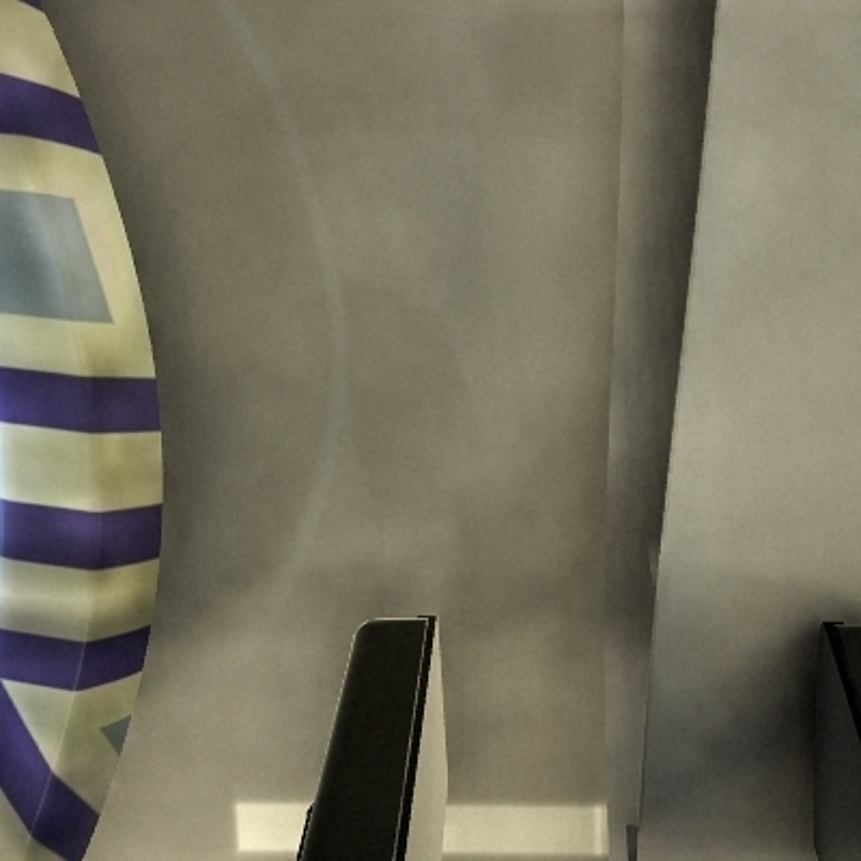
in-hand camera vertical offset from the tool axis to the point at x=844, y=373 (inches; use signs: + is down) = -1.2
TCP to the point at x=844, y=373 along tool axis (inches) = 0.4
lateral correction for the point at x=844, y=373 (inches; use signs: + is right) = +0.7
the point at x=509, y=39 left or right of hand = left
